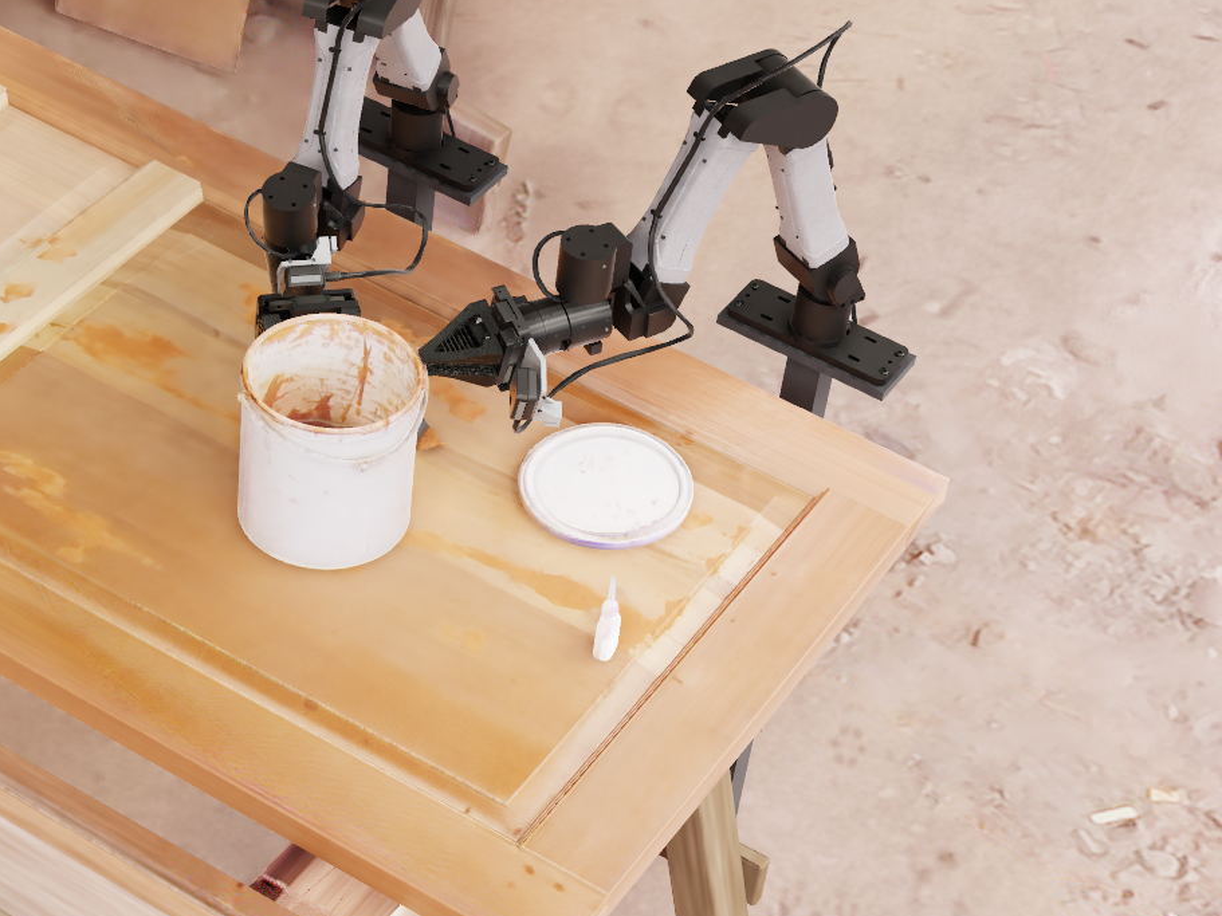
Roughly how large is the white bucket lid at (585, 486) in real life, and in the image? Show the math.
Physical span ~ 18.4 cm
Opposite edges: (518, 486), (693, 486)
Span in the image = 693 - 518 = 175 px
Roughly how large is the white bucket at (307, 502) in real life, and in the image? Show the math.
Physical span ~ 25.7 cm
Opposite edges: (315, 568), (341, 314)
Span in the image = sqrt((341 - 315)**2 + (568 - 314)**2) = 255 px
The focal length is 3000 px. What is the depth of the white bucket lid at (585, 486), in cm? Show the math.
Distance from the camera = focal length * physical span / span in the image = 3000 * 18.4 / 175 = 315.4 cm
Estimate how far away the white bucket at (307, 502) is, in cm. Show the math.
Distance from the camera = focal length * physical span / span in the image = 3000 * 25.7 / 255 = 302.4 cm
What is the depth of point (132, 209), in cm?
340.1
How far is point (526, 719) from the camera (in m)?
2.88
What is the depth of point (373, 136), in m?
3.50
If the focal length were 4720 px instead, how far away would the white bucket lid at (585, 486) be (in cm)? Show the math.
Distance from the camera = focal length * physical span / span in the image = 4720 * 18.4 / 175 = 496.3 cm
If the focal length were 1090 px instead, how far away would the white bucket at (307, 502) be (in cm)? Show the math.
Distance from the camera = focal length * physical span / span in the image = 1090 * 25.7 / 255 = 109.9 cm
